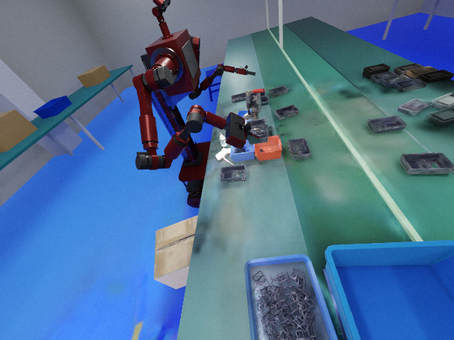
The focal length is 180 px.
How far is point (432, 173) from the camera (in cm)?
70.5
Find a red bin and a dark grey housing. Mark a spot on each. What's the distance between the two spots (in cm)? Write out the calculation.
Red bin: at (273, 152), depth: about 91.7 cm
Dark grey housing: at (284, 110), depth: about 125.1 cm
Offset across the image: about 36.9 cm
Depth offset = 125.1 - 91.7 = 33.4 cm
Distance = sqrt(offset across the image^2 + depth offset^2) = sqrt(36.9^2 + 33.4^2) = 49.8 cm
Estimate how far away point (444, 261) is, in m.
0.440
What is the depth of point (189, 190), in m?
1.724
